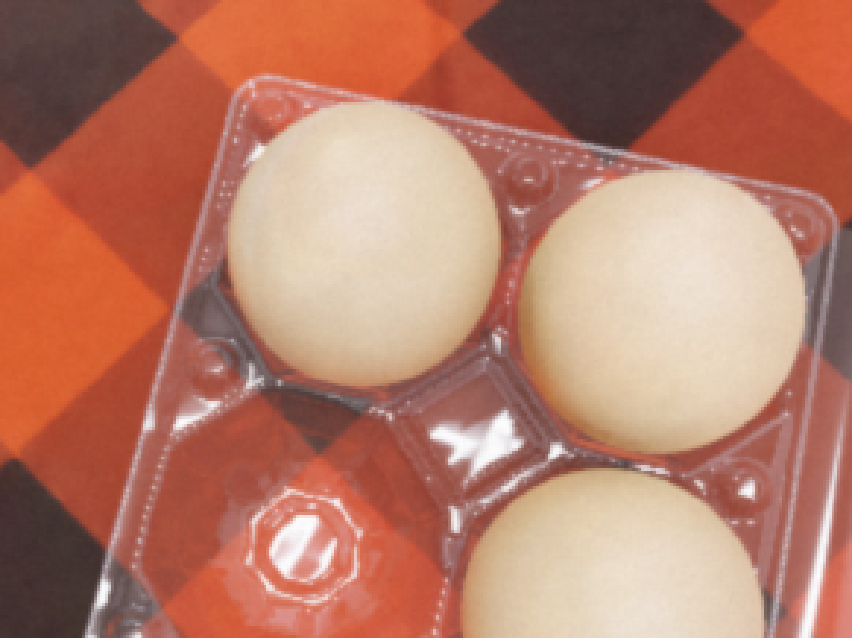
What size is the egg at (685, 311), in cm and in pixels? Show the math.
Actual size ≈ 4.3 cm
Opposite edges: (518, 311), (804, 311)
Size in pixels = 804 - 518 = 286 px
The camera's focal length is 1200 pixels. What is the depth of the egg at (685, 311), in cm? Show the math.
Distance = focal length * actual size / size in pixels = 1200 * 4.3 / 286 = 18.0 cm
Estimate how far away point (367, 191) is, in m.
0.17
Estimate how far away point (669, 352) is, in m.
0.17
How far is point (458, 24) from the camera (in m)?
0.24
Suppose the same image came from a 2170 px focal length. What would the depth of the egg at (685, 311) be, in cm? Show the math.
Distance = focal length * actual size / size in pixels = 2170 * 4.3 / 286 = 32.6 cm
